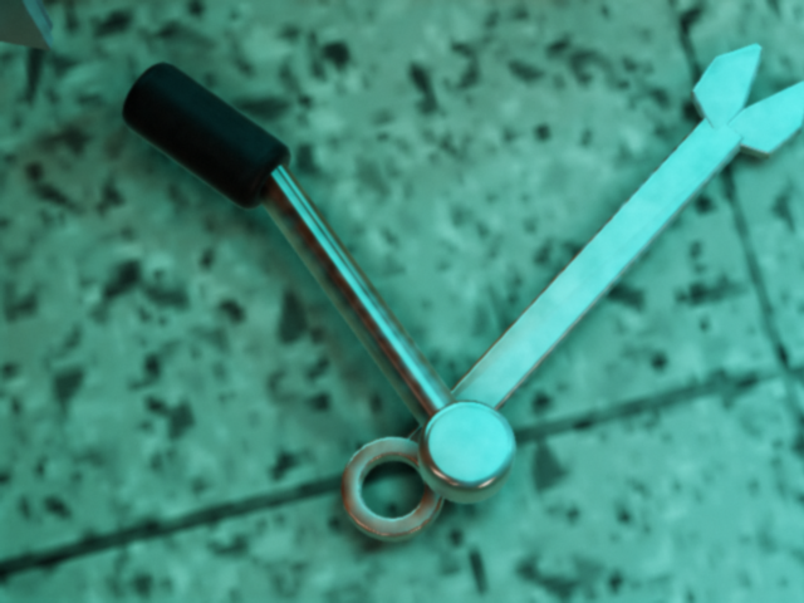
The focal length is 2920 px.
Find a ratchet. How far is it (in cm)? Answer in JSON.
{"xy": [476, 435], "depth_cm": 77.5}
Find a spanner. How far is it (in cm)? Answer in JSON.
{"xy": [667, 200], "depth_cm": 80.9}
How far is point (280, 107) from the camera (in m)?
0.826
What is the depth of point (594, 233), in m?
0.813
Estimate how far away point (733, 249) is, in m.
0.811
